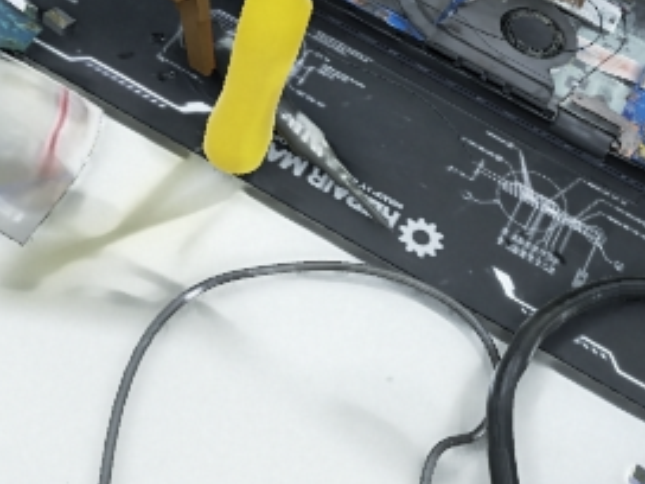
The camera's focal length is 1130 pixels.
How far is pixel (122, 231) from the zip bag near (8, 181)? Round it. -> 6 centimetres.
Could you work out the distance between pixel (359, 195) and pixel (563, 385)? Round it. -> 14 centimetres.
If I'm looking through this camera, how far away is the zip bag near (8, 181)? Round it. -> 56 centimetres.
What's the camera's distance to pixel (375, 262)? Round it. -> 59 centimetres.
Distance from pixel (337, 167) to pixel (100, 221)? Round it. -> 13 centimetres.
What is the depth value of pixel (359, 195)? Round it. -> 60 centimetres.
Distance, pixel (463, 186) to pixel (375, 262)? Round it. -> 8 centimetres.
